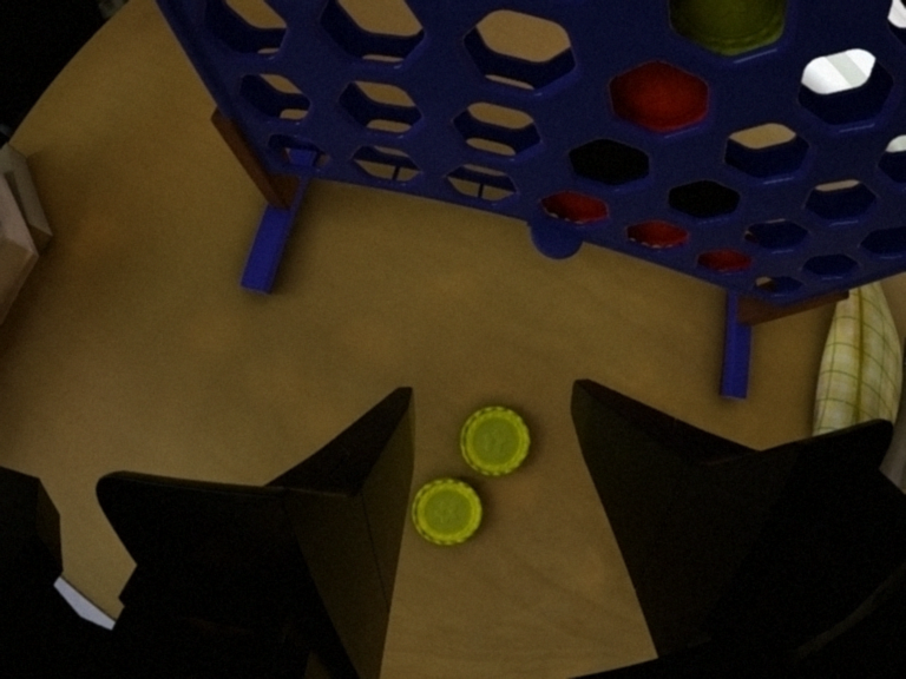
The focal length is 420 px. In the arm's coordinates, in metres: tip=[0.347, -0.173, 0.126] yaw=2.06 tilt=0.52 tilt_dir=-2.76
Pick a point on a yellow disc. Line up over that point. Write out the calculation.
Yellow disc: at (445, 501)
Spot straight below the gripper: (463, 401)
Error right in the image: about -0.010 m
Error up in the image: about -0.047 m
Image right, in the arm's axes = (cos(yaw), sin(yaw)) = (cos(2.06), sin(2.06)) = (-0.470, 0.883)
Image up, in the arm's axes = (-sin(yaw), cos(yaw)) = (-0.883, -0.470)
Move = error right * image right + error up * image up = -0.010 * (-0.470, 0.883) + (-0.047) * (-0.883, -0.470) = (0.046, 0.013) m
New position = tip + move = (0.347, -0.173) + (0.046, 0.013) = (0.393, -0.160) m
Length of the move = sqrt(0.046^2 + 0.013^2) = 0.048 m
Lined up before moving (within 0.02 m)? 0.048 >= 0.02, so no
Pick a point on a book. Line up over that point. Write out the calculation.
Book: at (24, 183)
Spot straight below the gripper: (463, 401)
Error right in the image: about -0.317 m
Error up in the image: about 0.148 m
Image right, in the arm's axes = (cos(yaw), sin(yaw)) = (cos(2.06), sin(2.06)) = (-0.470, 0.883)
Image up, in the arm's axes = (-sin(yaw), cos(yaw)) = (-0.883, -0.470)
Move = error right * image right + error up * image up = -0.317 * (-0.470, 0.883) + 0.148 * (-0.883, -0.470) = (0.018, -0.349) m
New position = tip + move = (0.347, -0.173) + (0.018, -0.349) = (0.365, -0.522) m
Length of the move = sqrt(0.018^2 + (-0.349)^2) = 0.349 m
Lined up before moving (within 0.02 m)? 0.349 >= 0.02, so no
